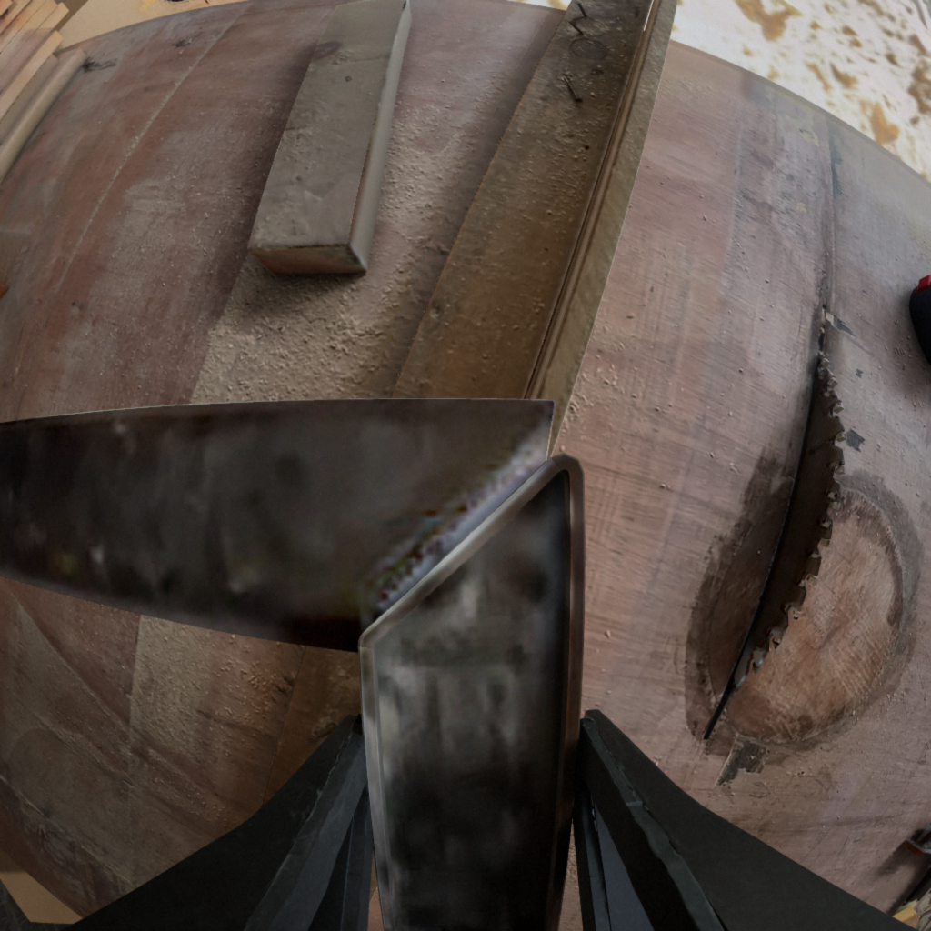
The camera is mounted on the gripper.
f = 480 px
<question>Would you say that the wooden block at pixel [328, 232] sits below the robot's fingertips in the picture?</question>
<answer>No.</answer>
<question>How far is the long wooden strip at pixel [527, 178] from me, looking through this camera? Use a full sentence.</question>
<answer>The camera sees the long wooden strip at pixel [527, 178] at a depth of 206 mm.</answer>
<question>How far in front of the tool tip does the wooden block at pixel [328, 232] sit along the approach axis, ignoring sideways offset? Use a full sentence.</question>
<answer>Ignoring sideways offset, the wooden block at pixel [328, 232] is ahead of the fingertips along the approach axis by 173 mm.</answer>
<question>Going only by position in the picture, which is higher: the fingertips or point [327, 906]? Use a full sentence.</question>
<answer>The fingertips are higher in the picture.</answer>
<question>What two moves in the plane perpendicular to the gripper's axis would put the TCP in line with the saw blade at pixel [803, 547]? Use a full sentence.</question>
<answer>To line the gripper up with the saw blade at pixel [803, 547] in its own frame, it should move 168 mm right and 27 mm down.</answer>
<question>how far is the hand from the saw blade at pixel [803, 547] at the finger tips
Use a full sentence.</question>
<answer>The Euclidean distance from the gripper fingertips to the saw blade is 204 mm.</answer>
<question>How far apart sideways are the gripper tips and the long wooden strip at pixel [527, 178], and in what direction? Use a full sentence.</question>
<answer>The side-to-side move that centers the gripper on the long wooden strip at pixel [527, 178] is 29 mm right.</answer>
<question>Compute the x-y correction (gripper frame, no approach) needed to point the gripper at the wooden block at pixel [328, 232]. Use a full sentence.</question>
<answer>In the tool frame, pointing the fingers straight at the wooden block at pixel [328, 232] calls for a shift of 68 mm left and 115 mm up.</answer>
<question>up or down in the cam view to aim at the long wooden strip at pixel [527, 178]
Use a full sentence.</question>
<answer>In my own camera frame, to point at the long wooden strip at pixel [527, 178] I have to go up.</answer>
